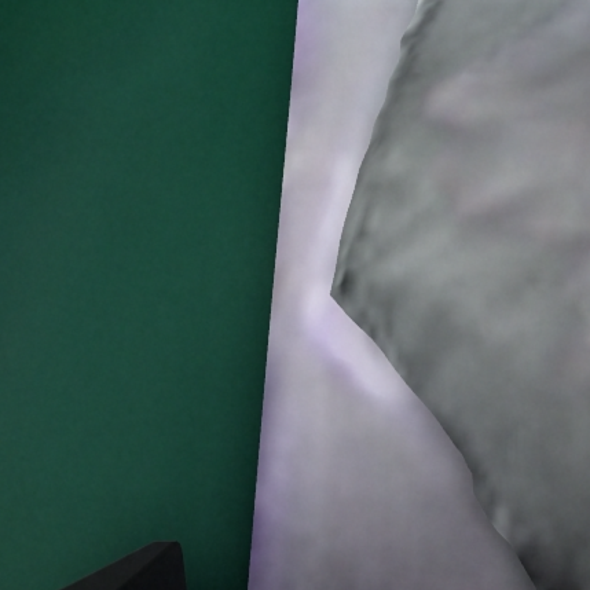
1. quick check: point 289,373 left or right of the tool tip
Left
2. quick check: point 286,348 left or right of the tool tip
Left
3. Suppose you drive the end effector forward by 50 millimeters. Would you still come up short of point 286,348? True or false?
False
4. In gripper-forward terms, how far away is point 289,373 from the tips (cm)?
2.2 centimeters
